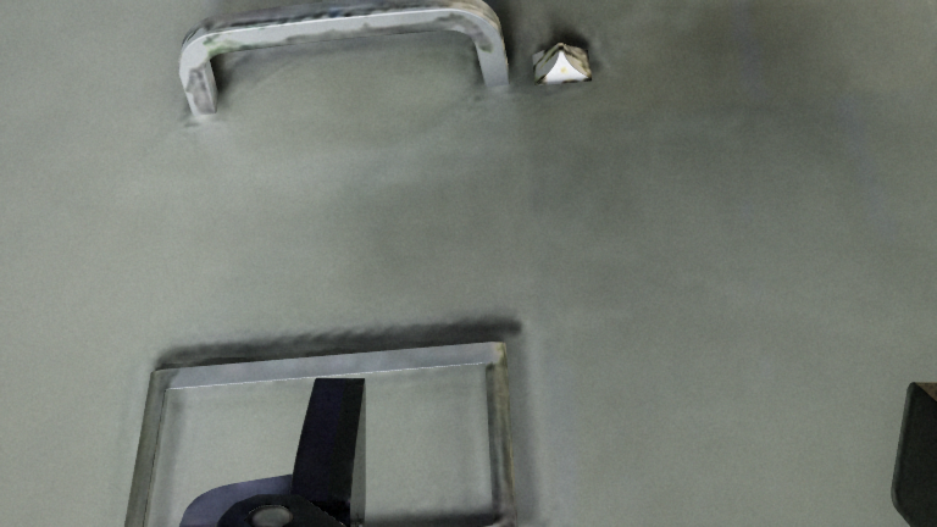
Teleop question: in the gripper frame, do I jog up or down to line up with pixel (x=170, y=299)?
Go down.

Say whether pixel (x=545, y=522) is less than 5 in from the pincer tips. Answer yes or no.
yes

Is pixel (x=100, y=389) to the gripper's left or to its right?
Left, judging by the image.

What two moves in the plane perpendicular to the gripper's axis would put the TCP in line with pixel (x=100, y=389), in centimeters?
Go 11.1 cm to the left and 3.1 cm down.

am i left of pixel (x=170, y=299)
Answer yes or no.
no

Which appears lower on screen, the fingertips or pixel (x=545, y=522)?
Pixel (x=545, y=522) is lower in the picture.

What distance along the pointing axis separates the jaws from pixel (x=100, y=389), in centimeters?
8.0 cm in the pointing direction.

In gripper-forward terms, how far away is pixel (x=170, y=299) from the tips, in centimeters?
I'd say 10.0 cm.

